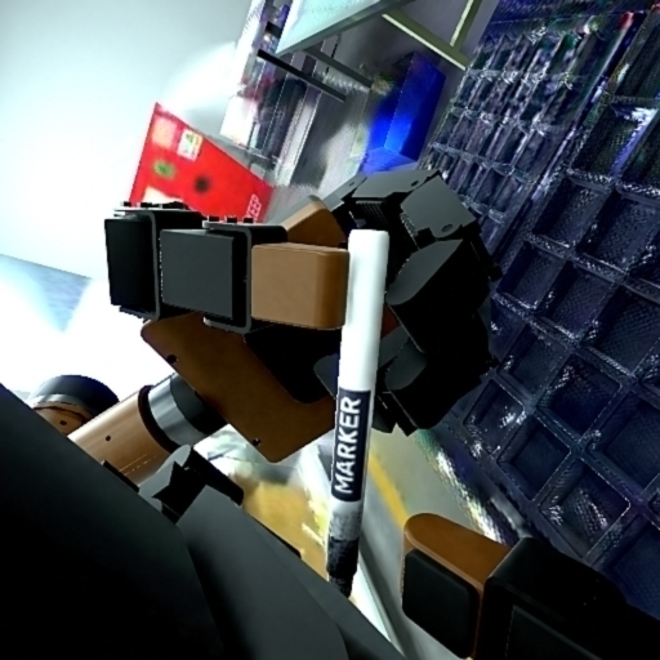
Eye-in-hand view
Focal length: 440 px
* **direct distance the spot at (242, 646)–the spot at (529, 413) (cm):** 49.2
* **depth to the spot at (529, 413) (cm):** 46.8
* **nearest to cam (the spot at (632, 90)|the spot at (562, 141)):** spot at (632, 90)
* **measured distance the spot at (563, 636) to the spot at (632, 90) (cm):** 55.2
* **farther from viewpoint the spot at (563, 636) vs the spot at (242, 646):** spot at (563, 636)
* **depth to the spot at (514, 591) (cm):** 10.3
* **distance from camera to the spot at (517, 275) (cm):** 53.7
